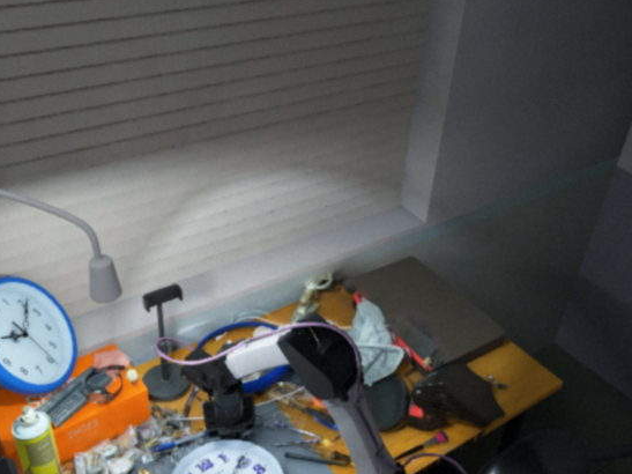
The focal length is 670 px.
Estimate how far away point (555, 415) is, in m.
2.741
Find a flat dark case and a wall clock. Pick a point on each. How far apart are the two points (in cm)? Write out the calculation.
Flat dark case: pixel (421, 312), depth ~ 177.8 cm
Wall clock: pixel (2, 313), depth ~ 135.8 cm
Difference across the image ~ 90.5 cm
Depth difference = 177.8 - 135.8 = 42.0 cm
Distance = sqrt(difference across the image**2 + depth difference**2) = sqrt(90.5**2 + 42.0**2) = 99.8 cm
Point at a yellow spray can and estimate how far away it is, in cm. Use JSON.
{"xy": [44, 463], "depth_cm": 123.1}
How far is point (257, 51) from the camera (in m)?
1.510
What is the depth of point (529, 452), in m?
1.574
